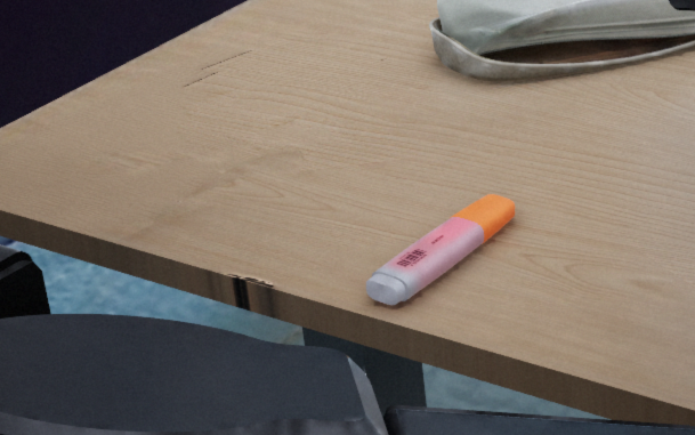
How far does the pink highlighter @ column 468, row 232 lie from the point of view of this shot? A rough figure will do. 108 centimeters
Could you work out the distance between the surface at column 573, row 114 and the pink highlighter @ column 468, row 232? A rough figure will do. 20 centimeters
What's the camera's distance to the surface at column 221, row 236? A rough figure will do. 114 centimeters
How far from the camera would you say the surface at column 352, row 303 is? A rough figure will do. 105 centimeters
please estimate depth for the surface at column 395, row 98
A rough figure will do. 130 centimeters
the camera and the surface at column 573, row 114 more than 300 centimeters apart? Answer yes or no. No
